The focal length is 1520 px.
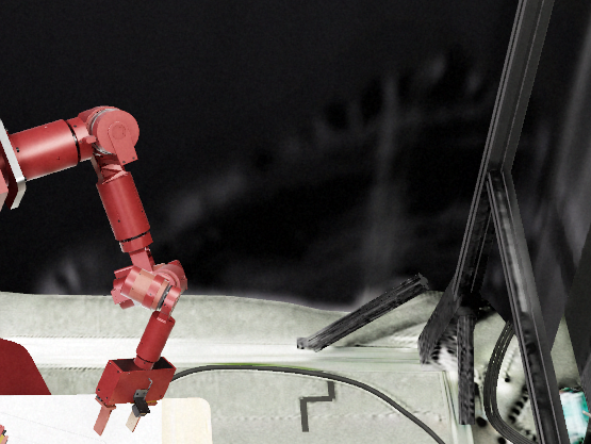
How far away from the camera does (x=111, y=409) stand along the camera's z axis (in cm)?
283.5

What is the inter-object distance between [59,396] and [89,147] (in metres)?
0.541

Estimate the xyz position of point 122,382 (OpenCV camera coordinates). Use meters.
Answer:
(-0.319, 0.297, 2.811)

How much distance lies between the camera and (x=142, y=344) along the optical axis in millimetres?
2827

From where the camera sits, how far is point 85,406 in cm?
309.6

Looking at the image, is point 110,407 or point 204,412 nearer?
point 110,407

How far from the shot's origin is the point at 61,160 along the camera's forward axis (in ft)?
9.494

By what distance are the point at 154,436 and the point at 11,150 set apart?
0.657 metres

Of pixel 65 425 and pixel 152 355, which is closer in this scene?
pixel 152 355

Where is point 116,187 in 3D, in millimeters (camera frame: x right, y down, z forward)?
(-355, -68, 3016)

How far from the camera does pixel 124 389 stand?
2824 millimetres

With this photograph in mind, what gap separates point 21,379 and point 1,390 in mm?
56

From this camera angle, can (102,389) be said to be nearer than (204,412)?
Yes

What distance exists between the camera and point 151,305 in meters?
2.792

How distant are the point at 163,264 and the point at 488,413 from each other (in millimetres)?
1294

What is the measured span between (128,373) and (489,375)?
1.565 metres

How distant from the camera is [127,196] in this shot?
3.025 metres

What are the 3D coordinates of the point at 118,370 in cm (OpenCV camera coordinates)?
(-32.5, 27.2, 279.8)

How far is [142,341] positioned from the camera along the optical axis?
2.829 meters

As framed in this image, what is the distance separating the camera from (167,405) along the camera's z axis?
313.5cm

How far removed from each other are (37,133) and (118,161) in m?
0.161
